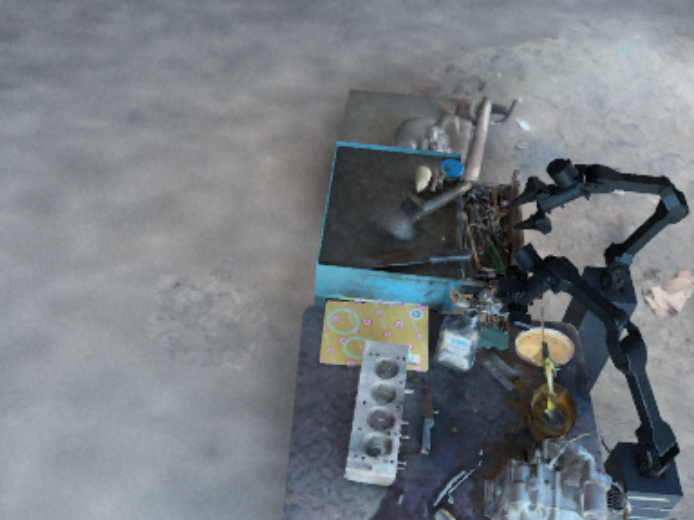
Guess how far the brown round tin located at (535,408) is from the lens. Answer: It's about 2.09 metres away.
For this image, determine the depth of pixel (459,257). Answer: It's roughly 2.25 metres from the lens.
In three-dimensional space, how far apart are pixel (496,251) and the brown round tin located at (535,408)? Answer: About 0.52 metres.
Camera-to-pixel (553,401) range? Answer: It's about 2.07 metres away.
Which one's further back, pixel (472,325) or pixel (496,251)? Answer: Pixel (496,251) is further away.
